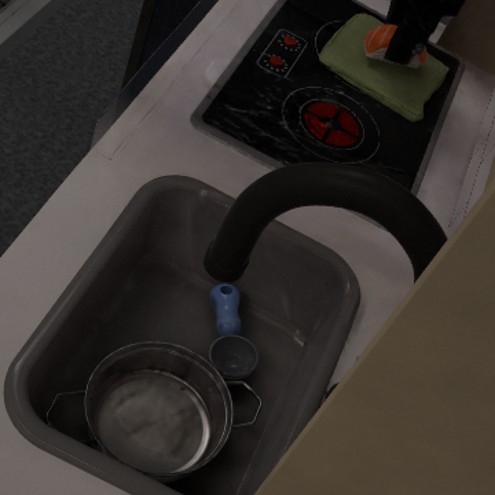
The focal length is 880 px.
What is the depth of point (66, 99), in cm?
155.4
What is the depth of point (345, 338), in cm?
62.9
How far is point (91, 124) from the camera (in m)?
1.54
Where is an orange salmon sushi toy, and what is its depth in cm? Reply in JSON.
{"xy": [380, 44], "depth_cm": 81.2}
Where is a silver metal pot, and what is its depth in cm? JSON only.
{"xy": [145, 415], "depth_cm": 60.9}
